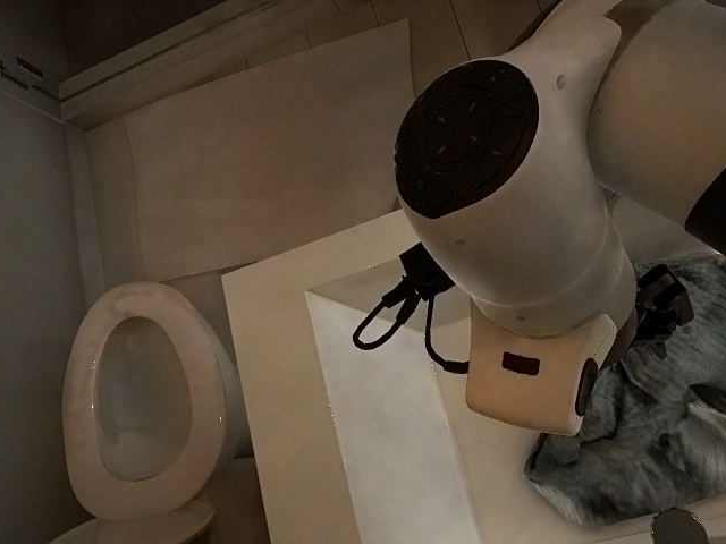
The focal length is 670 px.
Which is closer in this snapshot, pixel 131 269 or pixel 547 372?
pixel 547 372

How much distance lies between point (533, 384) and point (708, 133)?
0.163 metres

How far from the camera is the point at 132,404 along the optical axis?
4.755 feet

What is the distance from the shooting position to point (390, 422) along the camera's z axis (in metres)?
0.717

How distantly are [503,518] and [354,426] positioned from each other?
195 mm

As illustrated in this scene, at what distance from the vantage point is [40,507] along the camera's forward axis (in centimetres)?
149.7

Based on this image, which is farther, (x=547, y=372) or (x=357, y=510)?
(x=357, y=510)

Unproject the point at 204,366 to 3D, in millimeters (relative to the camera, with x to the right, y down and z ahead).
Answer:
(-299, 179, 1269)

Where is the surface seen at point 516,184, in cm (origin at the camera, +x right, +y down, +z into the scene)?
(6.1, -3.5, 26.4)

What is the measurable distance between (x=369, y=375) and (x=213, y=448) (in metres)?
0.610

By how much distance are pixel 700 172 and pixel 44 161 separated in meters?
1.932

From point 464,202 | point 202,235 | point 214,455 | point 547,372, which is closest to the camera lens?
point 464,202

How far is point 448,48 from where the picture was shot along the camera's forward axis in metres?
1.704

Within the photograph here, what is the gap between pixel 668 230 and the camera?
0.685m

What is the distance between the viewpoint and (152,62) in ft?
6.307

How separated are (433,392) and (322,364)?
0.484 feet

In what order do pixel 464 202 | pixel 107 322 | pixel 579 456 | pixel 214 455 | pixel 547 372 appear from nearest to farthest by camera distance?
pixel 464 202 → pixel 547 372 → pixel 579 456 → pixel 214 455 → pixel 107 322

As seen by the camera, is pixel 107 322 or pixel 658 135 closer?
pixel 658 135

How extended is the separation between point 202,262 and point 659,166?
1636mm

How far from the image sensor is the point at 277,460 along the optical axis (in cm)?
69.2

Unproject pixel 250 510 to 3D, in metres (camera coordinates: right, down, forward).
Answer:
(-0.228, 0.482, 1.355)

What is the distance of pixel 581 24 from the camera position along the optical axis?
30.5 cm

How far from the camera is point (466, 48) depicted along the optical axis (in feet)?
5.531
